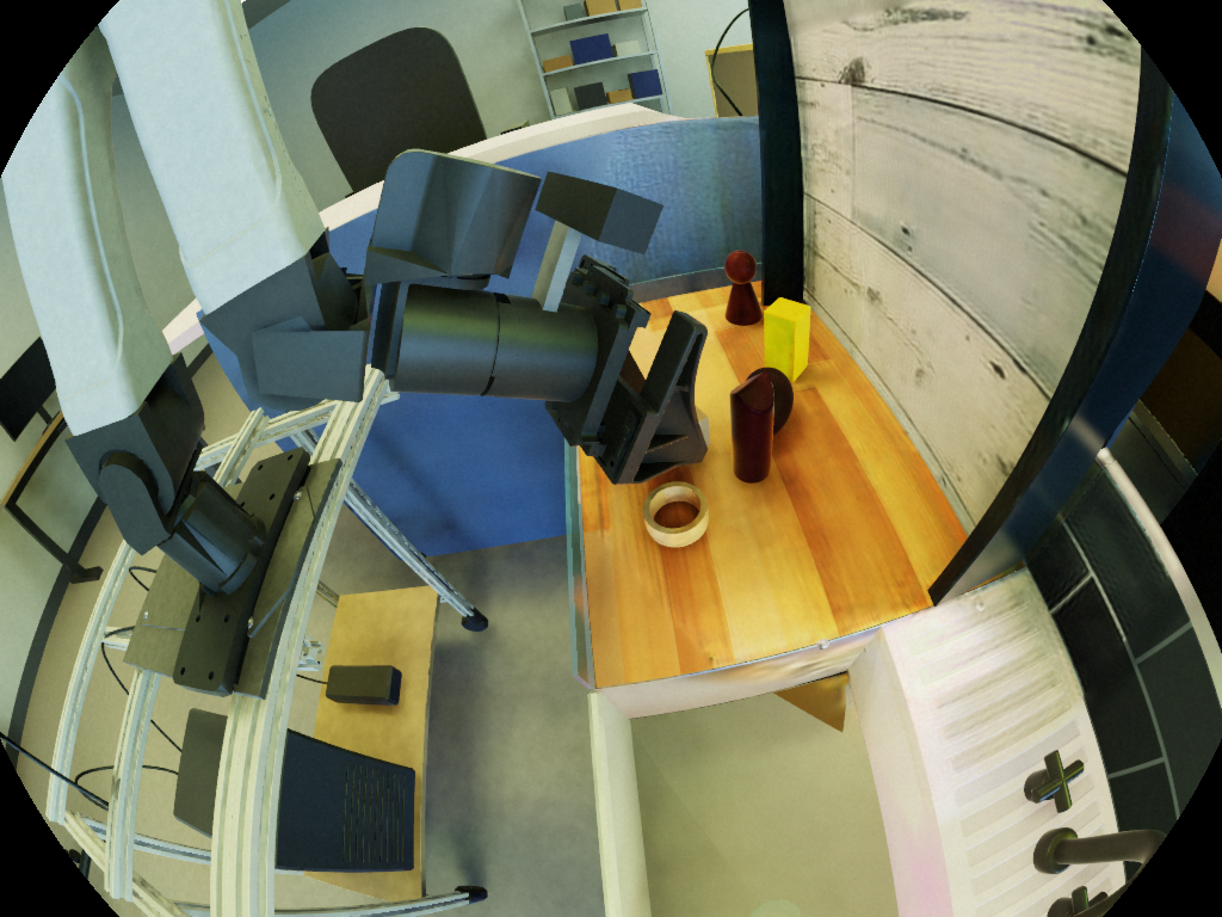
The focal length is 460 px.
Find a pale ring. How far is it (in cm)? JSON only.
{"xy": [689, 494], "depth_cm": 29.6}
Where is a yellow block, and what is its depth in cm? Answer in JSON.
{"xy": [795, 318], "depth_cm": 31.8}
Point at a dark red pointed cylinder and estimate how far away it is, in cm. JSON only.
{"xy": [755, 411], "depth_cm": 25.4}
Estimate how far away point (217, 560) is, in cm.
21.3
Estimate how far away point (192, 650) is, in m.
0.195
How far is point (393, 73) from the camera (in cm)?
85.7
